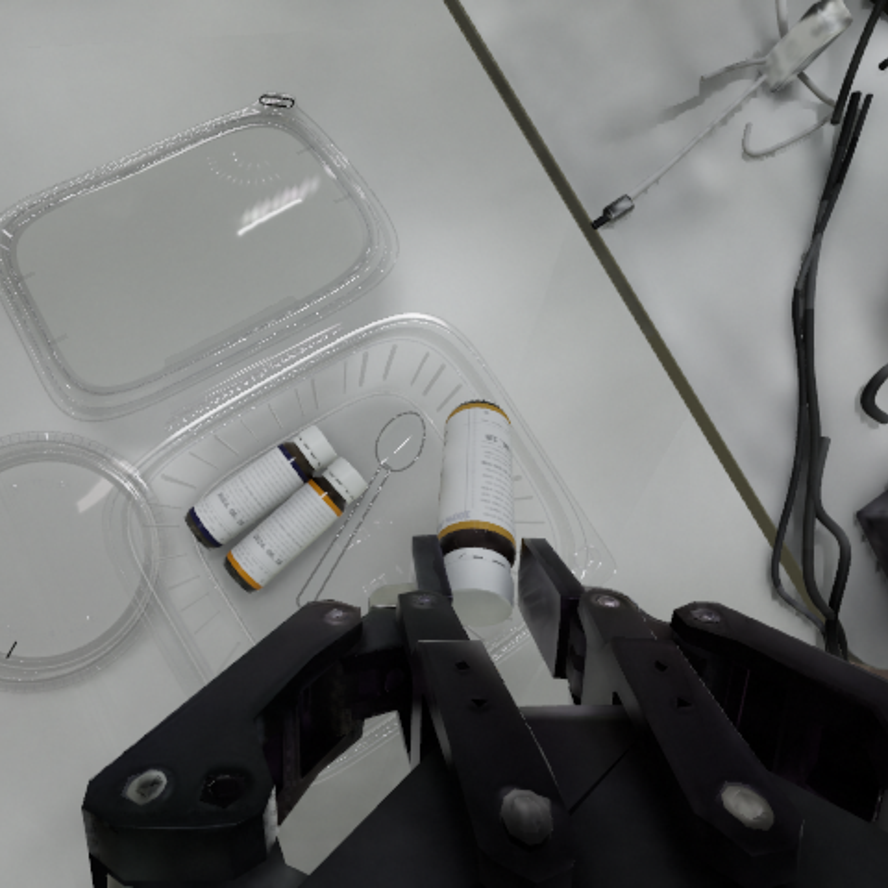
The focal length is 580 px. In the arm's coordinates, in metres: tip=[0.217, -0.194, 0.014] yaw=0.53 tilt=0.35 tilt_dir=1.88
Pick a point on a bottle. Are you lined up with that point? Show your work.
Bottle: pixel (269, 541)
Spot straight below the gripper: (459, 563)
Gap right in the image ≈ -0.069 m
Gap up in the image ≈ 0.002 m
Image right, in the arm's axes = (cos(yaw), sin(yaw)) = (cos(0.53), sin(0.53)) = (0.863, 0.506)
Image up, in the arm's axes = (-sin(yaw), cos(yaw)) = (-0.506, 0.863)
Move = gap right × image right + gap up × image up = -0.069 × (0.863, 0.506) + 0.002 × (-0.506, 0.863) = (-0.061, -0.033) m
New position = tip + move = (0.217, -0.194) + (-0.061, -0.033) = (0.156, -0.227) m
Length of the move = √((-0.061)² + (-0.033)²) = 0.069 m
Lined up (within 0.02 m)? 0.069 ≥ 0.02, so no
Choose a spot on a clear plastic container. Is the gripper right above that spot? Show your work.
Clear plastic container: pixel (108, 332)
Spot straight below the gripper: (459, 563)
Gap right in the image ≈ -0.147 m
Gap up in the image ≈ 0.101 m
Image right, in the arm's axes = (cos(yaw), sin(yaw)) = (cos(0.53), sin(0.53)) = (0.863, 0.506)
Image up, in the arm's axes = (-sin(yaw), cos(yaw)) = (-0.506, 0.863)
Move = gap right × image right + gap up × image up = -0.147 × (0.863, 0.506) + 0.101 × (-0.506, 0.863) = (-0.178, 0.013) m
New position = tip + move = (0.217, -0.194) + (-0.178, 0.013) = (0.039, -0.181) m
Length of the move = √((-0.178)² + 0.013²) = 0.178 m
Lined up (within 0.02 m)? 0.178 ≥ 0.02, so no
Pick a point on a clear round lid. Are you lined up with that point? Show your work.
Clear round lid: pixel (34, 594)
Spot straight below the gripper: (459, 563)
Gap right in the image ≈ -0.184 m
Gap up in the image ≈ -0.025 m
Image right, in the arm's axes = (cos(yaw), sin(yaw)) = (cos(0.53), sin(0.53)) = (0.863, 0.506)
Image up, in the arm's axes = (-sin(yaw), cos(yaw)) = (-0.506, 0.863)
Move = gap right × image right + gap up × image up = -0.184 × (0.863, 0.506) + (-0.025) × (-0.506, 0.863) = (-0.146, -0.115) m
New position = tip + move = (0.217, -0.194) + (-0.146, -0.115) = (0.071, -0.309) m
Length of the move = √((-0.146)² + (-0.115)²) = 0.186 m
Lined up (within 0.02 m)? 0.186 ≥ 0.02, so no
